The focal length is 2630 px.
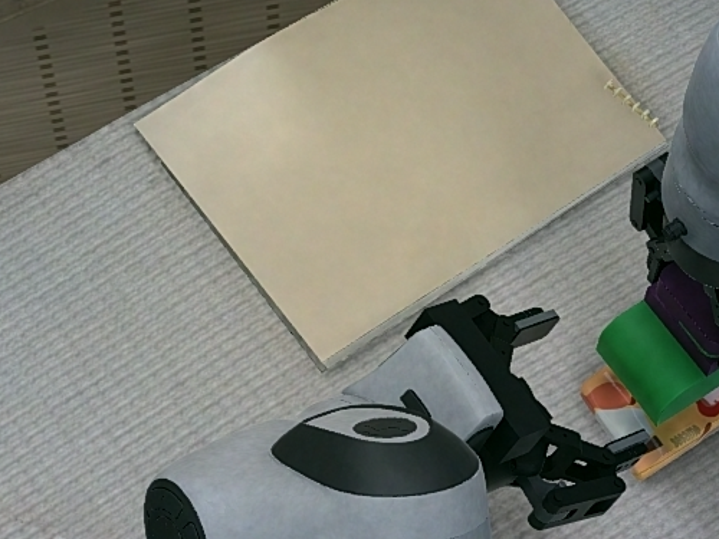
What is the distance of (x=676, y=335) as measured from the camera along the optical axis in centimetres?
160.2

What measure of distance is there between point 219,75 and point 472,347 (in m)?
0.43

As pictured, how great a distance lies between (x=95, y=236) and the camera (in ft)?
5.75

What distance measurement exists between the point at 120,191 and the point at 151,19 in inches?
21.09

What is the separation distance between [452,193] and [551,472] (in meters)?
0.30

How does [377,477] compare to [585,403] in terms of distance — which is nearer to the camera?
[377,477]

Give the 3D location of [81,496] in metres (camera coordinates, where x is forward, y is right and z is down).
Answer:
(1.679, -0.177, 0.145)

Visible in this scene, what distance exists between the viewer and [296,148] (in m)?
1.77

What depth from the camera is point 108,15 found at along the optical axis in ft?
7.40

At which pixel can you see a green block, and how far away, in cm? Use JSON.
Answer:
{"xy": [660, 381], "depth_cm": 159.9}

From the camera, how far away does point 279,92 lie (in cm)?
178.6

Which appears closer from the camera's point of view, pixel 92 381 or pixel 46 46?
pixel 92 381

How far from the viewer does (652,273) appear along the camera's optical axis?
1598 mm

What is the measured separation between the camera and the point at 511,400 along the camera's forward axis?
1.42 m

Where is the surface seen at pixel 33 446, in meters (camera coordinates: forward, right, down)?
(1.693, -0.209, 0.114)

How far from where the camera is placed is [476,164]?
1774 millimetres

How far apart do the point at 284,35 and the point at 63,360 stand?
27.4cm
